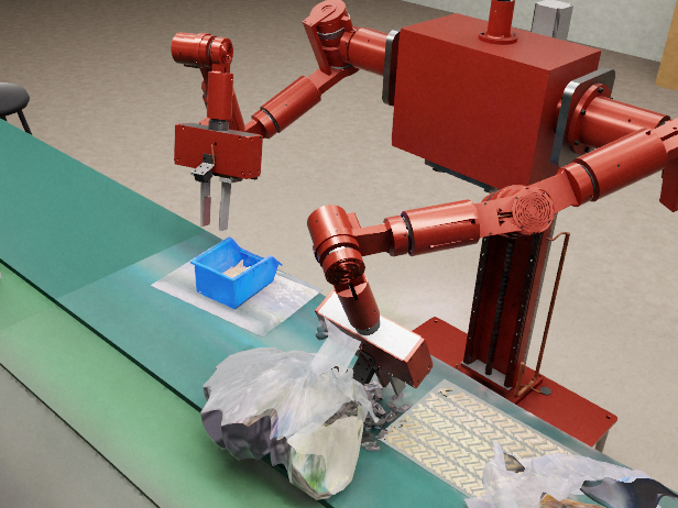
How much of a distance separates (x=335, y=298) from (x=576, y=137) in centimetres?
48.4

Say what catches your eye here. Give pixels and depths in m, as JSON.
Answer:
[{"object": "blue plastic bin", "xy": [223, 289], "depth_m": 1.357}]

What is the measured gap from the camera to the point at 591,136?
3.998 feet

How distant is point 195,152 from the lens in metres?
1.37

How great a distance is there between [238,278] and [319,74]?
1.727ft

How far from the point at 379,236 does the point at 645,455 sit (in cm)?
148.9

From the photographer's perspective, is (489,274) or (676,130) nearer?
(676,130)

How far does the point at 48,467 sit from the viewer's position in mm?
1076

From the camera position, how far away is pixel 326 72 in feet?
5.24

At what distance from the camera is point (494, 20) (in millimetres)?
1288

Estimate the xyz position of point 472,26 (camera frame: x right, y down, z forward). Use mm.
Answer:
(241, -410, 1381)

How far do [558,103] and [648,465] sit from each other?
1.25 m

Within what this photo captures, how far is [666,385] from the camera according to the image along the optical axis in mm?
2342

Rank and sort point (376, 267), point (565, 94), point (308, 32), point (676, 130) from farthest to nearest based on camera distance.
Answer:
point (376, 267), point (308, 32), point (565, 94), point (676, 130)

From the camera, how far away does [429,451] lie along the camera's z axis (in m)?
1.10

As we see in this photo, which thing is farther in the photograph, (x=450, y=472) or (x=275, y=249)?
(x=275, y=249)

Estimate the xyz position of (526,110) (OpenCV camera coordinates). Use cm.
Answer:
(30.3, -23.2, 123.5)

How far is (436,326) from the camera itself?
2129mm
